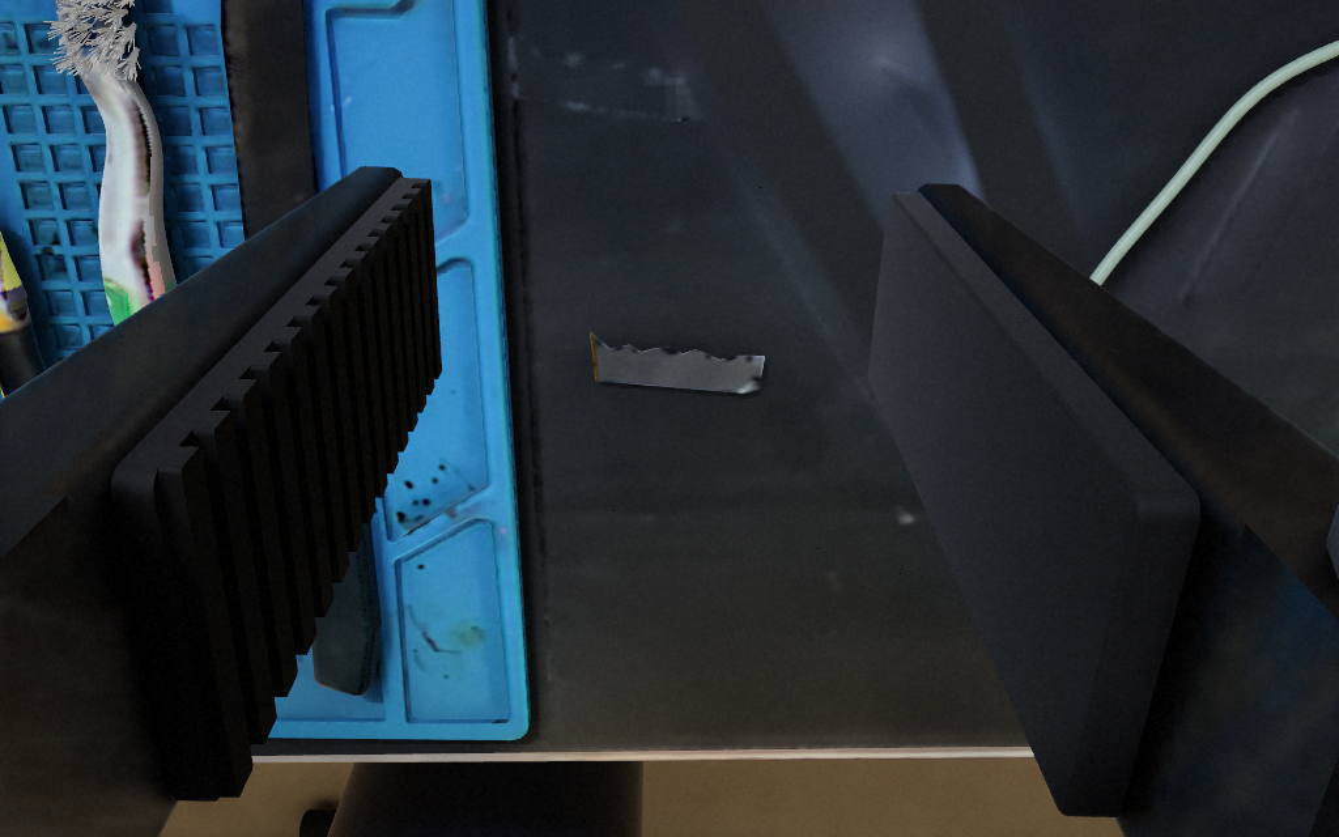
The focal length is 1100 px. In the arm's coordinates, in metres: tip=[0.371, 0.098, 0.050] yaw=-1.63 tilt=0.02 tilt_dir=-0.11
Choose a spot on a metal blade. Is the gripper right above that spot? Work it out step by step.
Metal blade: pixel (624, 362)
Where the gripper would land: (658, 100)
Gap right in the image ≈ -0.006 m
Gap up in the image ≈ -0.059 m
Image right, in the arm's axes = (cos(yaw), sin(yaw)) = (cos(-1.63), sin(-1.63)) = (-0.059, -0.998)
Image up, in the arm's axes = (-sin(yaw), cos(yaw)) = (0.998, -0.059)
Move = gap right × image right + gap up × image up = -0.006 × (-0.059, -0.998) + (-0.059) × (0.998, -0.059) = (-0.059, 0.009) m
Target = tip + move = (0.371, 0.098) + (-0.059, 0.009) = (0.312, 0.107) m
Distance to move = √((-0.059)² + 0.009²) = 0.060 m
Lined up (within 0.02 m)? 0.060 ≥ 0.02, so no
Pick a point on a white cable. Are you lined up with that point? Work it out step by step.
White cable: pixel (1173, 183)
Where the gripper would land: (658, 100)
Gap right in the image ≈ 0.112 m
Gap up in the image ≈ -0.013 m
Image right, in the arm's axes = (cos(yaw), sin(yaw)) = (cos(-1.63), sin(-1.63)) = (-0.059, -0.998)
Image up, in the arm's axes = (-sin(yaw), cos(yaw)) = (0.998, -0.059)
Move = gap right × image right + gap up × image up = 0.112 × (-0.059, -0.998) + (-0.013) × (0.998, -0.059) = (-0.020, -0.111) m
Target = tip + move = (0.371, 0.098) + (-0.020, -0.111) = (0.351, -0.013) m
Distance to move = √((-0.020)² + (-0.111)²) = 0.113 m
Lined up (within 0.02 m)? 0.113 ≥ 0.02, so no
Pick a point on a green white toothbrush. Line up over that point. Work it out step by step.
Green white toothbrush: pixel (124, 101)
Where the gripper would land: (658, 100)
Gap right in the image ≈ -0.108 m
Gap up in the image ≈ -0.001 m
Image right, in the arm's axes = (cos(yaw), sin(yaw)) = (cos(-1.63), sin(-1.63)) = (-0.059, -0.998)
Image up, in the arm's axes = (-sin(yaw), cos(yaw)) = (0.998, -0.059)
Move = gap right × image right + gap up × image up = -0.108 × (-0.059, -0.998) + (-0.001) × (0.998, -0.059) = (0.005, 0.108) m
Target = tip + move = (0.371, 0.098) + (0.005, 0.108) = (0.376, 0.206) m
Distance to move = √(0.005² + 0.108²) = 0.108 m
Lined up before the move (within 0.02 m)? 0.108 ≥ 0.02, so no
